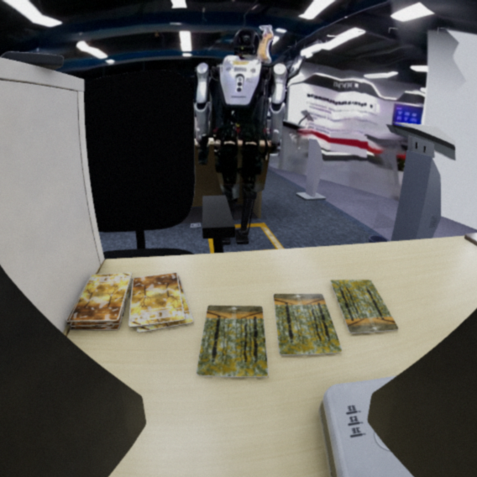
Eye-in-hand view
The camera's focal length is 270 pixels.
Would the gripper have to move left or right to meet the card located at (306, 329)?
Right
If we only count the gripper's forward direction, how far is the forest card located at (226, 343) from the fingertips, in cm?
13.9 centimetres
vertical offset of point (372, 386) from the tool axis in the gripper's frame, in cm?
Down 3.3 centimetres
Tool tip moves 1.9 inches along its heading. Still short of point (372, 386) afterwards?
Yes
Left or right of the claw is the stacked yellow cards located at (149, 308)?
Left
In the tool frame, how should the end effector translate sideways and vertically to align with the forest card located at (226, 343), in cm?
Left 2.2 centimetres and down 1.9 centimetres
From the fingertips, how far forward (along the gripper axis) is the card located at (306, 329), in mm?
156 millimetres
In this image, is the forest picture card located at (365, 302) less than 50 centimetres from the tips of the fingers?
Yes
